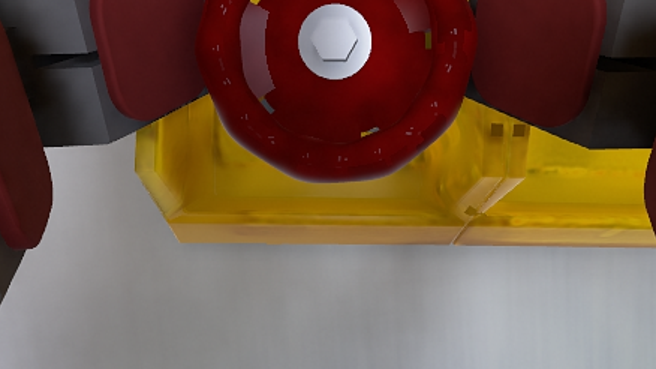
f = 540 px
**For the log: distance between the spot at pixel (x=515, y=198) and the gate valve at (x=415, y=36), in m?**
Roughly 0.159 metres

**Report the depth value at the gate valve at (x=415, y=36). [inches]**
Roughly 4.8 inches

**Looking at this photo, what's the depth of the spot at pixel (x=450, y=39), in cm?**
Roughly 11.4 centimetres

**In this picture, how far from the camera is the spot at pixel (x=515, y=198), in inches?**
Roughly 10.2 inches

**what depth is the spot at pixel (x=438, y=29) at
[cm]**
Roughly 11.5 centimetres

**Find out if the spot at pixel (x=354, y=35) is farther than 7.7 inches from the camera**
No

